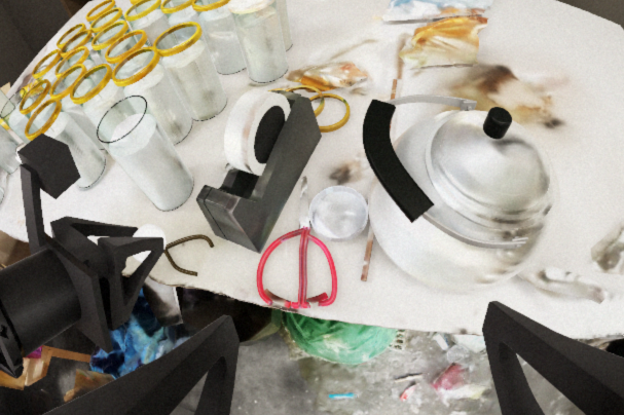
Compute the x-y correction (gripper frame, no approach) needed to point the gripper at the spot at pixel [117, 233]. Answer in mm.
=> 204 millimeters to the left, then 35 millimeters down
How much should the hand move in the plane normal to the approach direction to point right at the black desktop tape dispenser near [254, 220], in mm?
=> 105 millimeters to the left, then 74 millimeters down
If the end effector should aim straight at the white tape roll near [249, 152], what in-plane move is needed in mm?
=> 101 millimeters to the left, then 2 millimeters up
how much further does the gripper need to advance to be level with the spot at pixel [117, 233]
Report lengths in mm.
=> approx. 131 millimeters
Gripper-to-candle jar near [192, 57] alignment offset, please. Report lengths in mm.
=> 211 millimeters to the left, then 111 millimeters up
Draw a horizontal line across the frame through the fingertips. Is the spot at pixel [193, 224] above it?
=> yes
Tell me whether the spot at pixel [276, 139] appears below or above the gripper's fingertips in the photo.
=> above
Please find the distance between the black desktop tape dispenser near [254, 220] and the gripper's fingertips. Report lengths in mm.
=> approx. 266 millimeters
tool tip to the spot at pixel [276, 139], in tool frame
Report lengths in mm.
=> 84 millimeters to the left, then 3 millimeters up, then 285 millimeters forward
